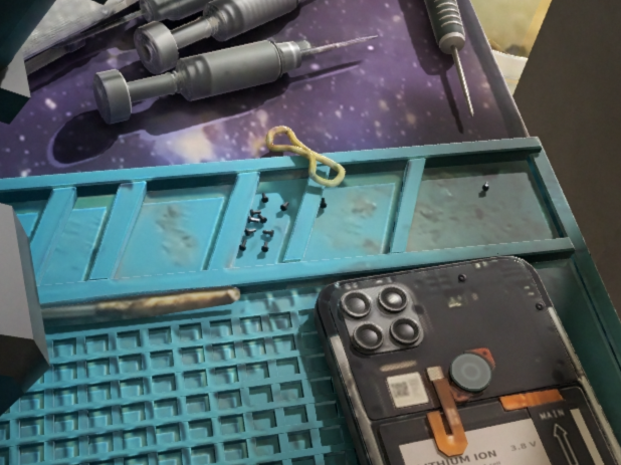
- What is the distance between the camera and the open black phone at (468, 436), in cm?
- 27.8 cm.
- What distance separates the yellow rubber band at (297, 147) from the camera, in cm?
- 34.0 cm.
- distance from camera to point (222, 54), in cm?
- 35.5 cm.
